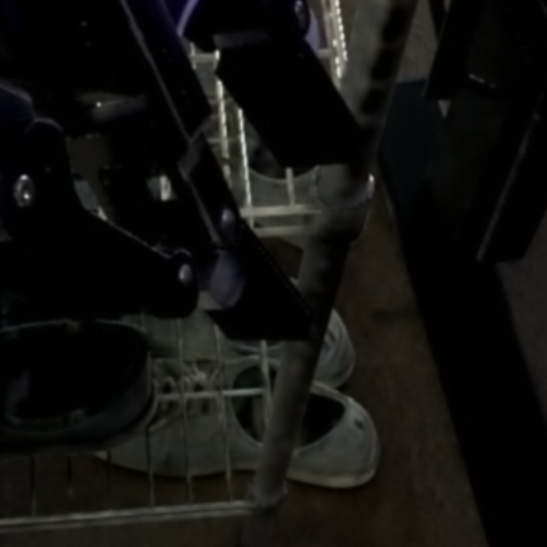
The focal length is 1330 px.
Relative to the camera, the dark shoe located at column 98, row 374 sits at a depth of 39.6 inches.
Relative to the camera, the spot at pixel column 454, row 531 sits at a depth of 45.7 inches.
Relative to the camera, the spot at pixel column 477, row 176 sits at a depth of 43.0 inches.
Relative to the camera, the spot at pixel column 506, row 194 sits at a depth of 25.4 inches.
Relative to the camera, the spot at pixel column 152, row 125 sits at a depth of 9.6 inches.
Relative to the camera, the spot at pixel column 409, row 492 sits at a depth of 46.2 inches.
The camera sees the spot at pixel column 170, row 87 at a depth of 9.5 inches.
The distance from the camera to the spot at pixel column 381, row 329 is 49.1 inches.
